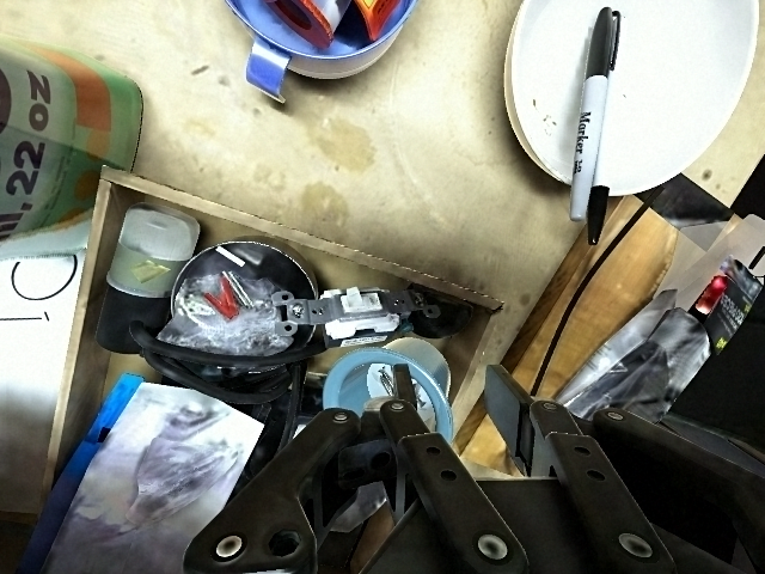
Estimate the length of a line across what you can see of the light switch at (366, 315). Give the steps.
True size ≈ 9.8 cm
Endpoints: (285, 321), (439, 311)
Size in pixels = √((439 − 285)² + (321 − 311)²) = 154 px
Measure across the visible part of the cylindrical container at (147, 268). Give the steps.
True size ≈ 8.9 cm
Endpoints: (122, 353), (167, 206)
Size in pixels = √((167 − 122)² + (353 − 206)²) = 154 px
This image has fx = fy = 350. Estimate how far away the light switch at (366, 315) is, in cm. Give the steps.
Distance = focal length × true size ÷ size in pixels = 350 × 9.8 ÷ 154 = 22.3 cm
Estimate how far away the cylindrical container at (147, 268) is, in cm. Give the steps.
Distance = focal length × true size ÷ size in pixels = 350 × 8.9 ÷ 154 = 20.2 cm
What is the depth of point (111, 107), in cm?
18.2
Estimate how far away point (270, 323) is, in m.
0.21
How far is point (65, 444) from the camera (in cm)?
22.2
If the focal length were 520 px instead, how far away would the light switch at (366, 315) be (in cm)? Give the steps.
Distance = focal length × true size ÷ size in pixels = 520 × 9.8 ÷ 154 = 33.1 cm
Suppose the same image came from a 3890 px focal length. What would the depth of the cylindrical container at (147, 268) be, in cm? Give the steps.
Distance = focal length × true size ÷ size in pixels = 3890 × 8.9 ÷ 154 = 224.8 cm
